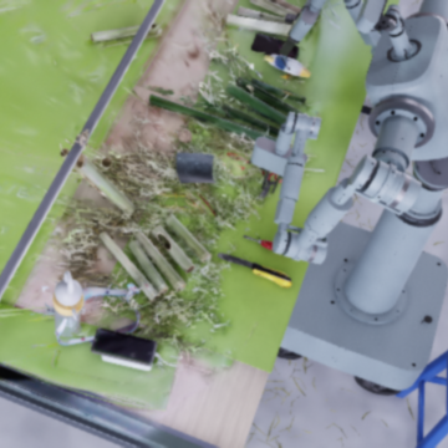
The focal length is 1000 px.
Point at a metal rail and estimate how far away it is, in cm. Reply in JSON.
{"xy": [18, 255], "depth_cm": 259.9}
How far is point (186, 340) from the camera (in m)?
2.808
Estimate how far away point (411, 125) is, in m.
2.519
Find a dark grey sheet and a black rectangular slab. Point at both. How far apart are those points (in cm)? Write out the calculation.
Dark grey sheet: pixel (191, 169), depth ≈ 314.2 cm
Black rectangular slab: pixel (144, 346), depth ≈ 274.5 cm
Difference across the image ≈ 52.8 cm
Depth difference = 314.2 - 274.5 = 39.7 cm
Distance = √(difference across the image² + depth difference²) = √(52.8² + 39.7²) = 66.1 cm
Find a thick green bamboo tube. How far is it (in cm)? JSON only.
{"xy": [254, 103], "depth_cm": 331.0}
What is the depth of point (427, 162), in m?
2.778
